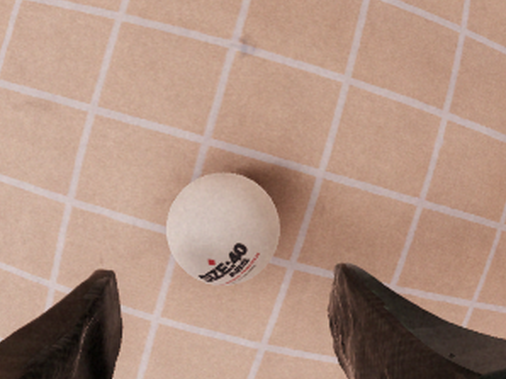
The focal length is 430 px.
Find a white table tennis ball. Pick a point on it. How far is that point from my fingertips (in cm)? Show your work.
Where the fingertips would meet: pixel (229, 296), depth ≈ 11.7 cm
White table tennis ball: pixel (231, 235), depth ≈ 13.3 cm
Forward = object depth − fingertip depth = 13.3 − 11.7 = 1.6 cm
Right of the fingertips ≈ 0.1 cm
Down from the fingertips ≈ -1.5 cm
Total distance = √(forward² + right² + down²) = √(1.6² + 0.1² + (-1.5)²) = 2.2 cm
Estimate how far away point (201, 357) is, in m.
0.177
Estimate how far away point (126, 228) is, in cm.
17.4
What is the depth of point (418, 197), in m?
0.171
